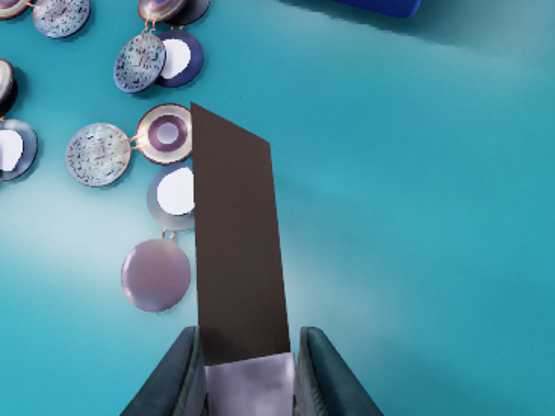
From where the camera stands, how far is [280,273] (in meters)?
0.108

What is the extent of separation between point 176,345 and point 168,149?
0.330 ft

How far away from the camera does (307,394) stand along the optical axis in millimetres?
79

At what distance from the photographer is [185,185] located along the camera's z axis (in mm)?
170

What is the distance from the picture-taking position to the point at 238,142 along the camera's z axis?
4.55 inches

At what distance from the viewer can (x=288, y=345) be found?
0.104 m

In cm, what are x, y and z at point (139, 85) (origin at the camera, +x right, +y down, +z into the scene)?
(-5.2, -4.6, 17.6)

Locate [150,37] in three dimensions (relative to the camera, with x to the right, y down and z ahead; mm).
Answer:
(-49, -66, 178)

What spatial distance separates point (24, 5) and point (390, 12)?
149 millimetres

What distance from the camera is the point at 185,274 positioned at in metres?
0.169

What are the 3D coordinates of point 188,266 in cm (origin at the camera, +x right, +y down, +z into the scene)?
(-3.1, 2.0, 16.9)

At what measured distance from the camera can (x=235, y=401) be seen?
0.099 meters

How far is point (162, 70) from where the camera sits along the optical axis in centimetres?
17.4

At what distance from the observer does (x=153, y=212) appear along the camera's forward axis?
17.2 cm
